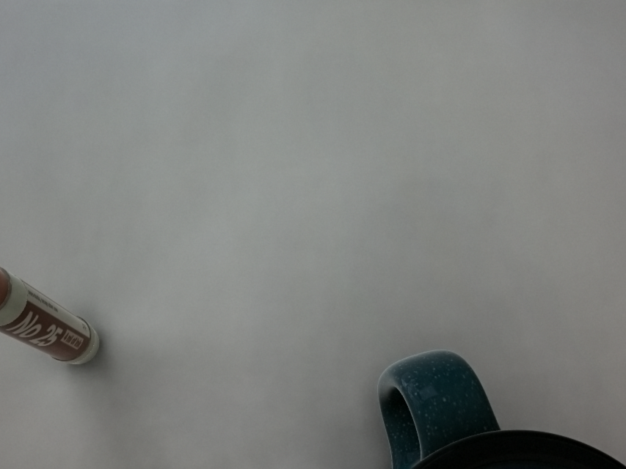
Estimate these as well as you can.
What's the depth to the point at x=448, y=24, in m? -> 0.356 meters
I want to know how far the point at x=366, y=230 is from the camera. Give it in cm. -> 31.8 centimeters
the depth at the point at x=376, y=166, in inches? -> 12.9 inches
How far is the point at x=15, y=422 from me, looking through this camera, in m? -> 0.286 meters
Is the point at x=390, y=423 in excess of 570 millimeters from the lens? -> nope
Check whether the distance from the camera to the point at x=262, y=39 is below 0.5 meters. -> yep
